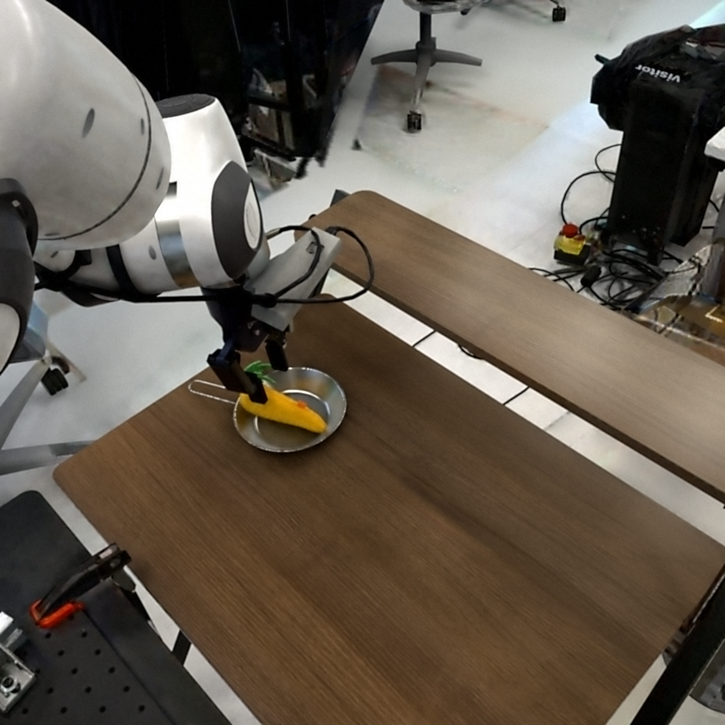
### Which is at a greater distance from the camera, the spot at pixel (378, 718) or the spot at pixel (282, 501)?
A: the spot at pixel (282, 501)
B: the spot at pixel (378, 718)
A: the spot at pixel (282, 501)

### Of the spot at pixel (343, 372) and the spot at pixel (660, 547), which one is farther from the camera?
A: the spot at pixel (660, 547)
B: the spot at pixel (343, 372)
B: the spot at pixel (343, 372)

### Measure how far the yellow toy at (298, 416) and the spot at pixel (378, 718) are from each other.
A: 6.6 inches
B: 13.8 inches
C: 9.6 inches
B: 13.8 inches

### By what amount is the spot at pixel (643, 190) deeper than the spot at pixel (478, 510)?
A: 168.2 inches
B: 48.4 inches
C: 90.2 inches
D: 313.4 inches
B: 48.4 inches

### Now find how far the spot at pixel (393, 492) is from the spot at pixel (282, 501).
A: 9.0 inches
B: 4.9 inches
C: 2.7 inches
B: 4.9 inches

### How far apart, point to point, are the spot at pixel (343, 372) and the spot at pixel (478, 510)?
A: 10.5 inches
B: 18.0 inches
A: 10.5 inches

